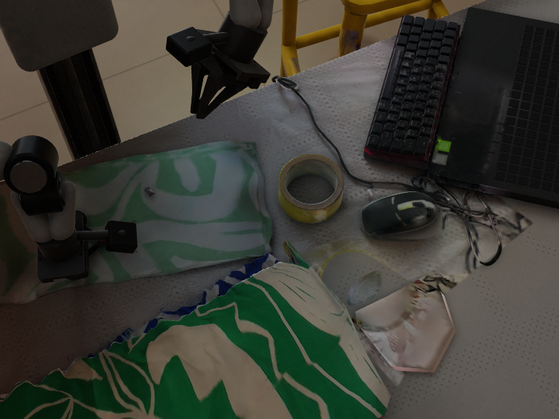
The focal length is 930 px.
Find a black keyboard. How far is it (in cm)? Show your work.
Position in the image: (423, 81)
Edge pixels: (382, 82), (443, 97)
Apparent size = √((443 - 382)² + (97 - 82)²) = 63 px
Actual size ≈ 10.5 cm
Distance = focal length × actual size / apparent size = 930 × 10.5 / 63 = 155.0 cm
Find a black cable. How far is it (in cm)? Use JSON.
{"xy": [434, 196], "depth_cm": 146.7}
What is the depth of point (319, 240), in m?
1.44
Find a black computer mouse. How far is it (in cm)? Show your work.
Position in the image: (399, 212)
Edge pixels: (362, 220), (435, 206)
Apparent size = √((435 - 362)² + (220 - 206)²) = 74 px
Actual size ≈ 11.7 cm
Distance = focal length × actual size / apparent size = 930 × 11.7 / 74 = 147.0 cm
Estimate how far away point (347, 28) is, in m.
1.67
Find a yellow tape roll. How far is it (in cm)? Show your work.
Position in the image: (306, 214)
Edge pixels: (309, 223), (312, 154)
Apparent size = √((312 - 309)² + (223 - 154)²) = 69 px
Actual size ≈ 11.0 cm
Distance = focal length × actual size / apparent size = 930 × 11.0 / 69 = 148.3 cm
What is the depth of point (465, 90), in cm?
155.2
